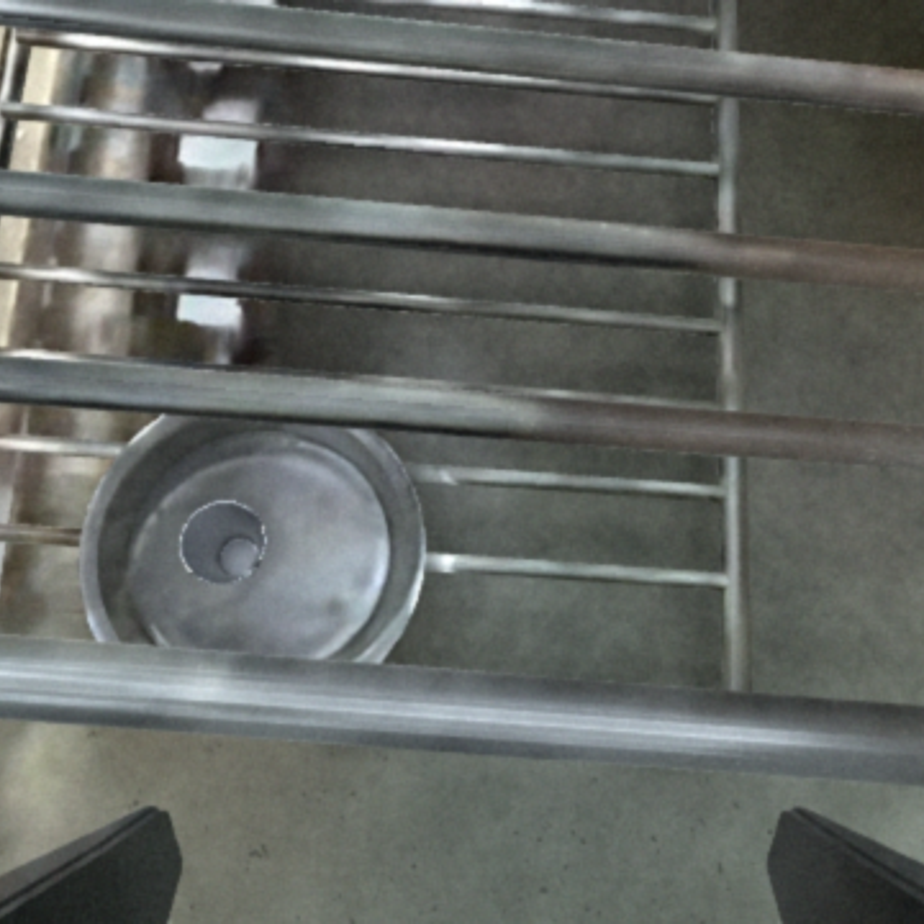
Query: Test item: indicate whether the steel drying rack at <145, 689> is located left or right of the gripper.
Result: Hmm, left.
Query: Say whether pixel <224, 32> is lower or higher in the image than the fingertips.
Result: In the image, pixel <224, 32> appears higher than the fingertips.
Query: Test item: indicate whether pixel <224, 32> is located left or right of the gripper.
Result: Hmm, left.
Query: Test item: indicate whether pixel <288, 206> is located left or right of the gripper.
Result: Hmm, left.
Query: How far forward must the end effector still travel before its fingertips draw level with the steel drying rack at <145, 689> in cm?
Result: About 13.3 centimetres, forward only.
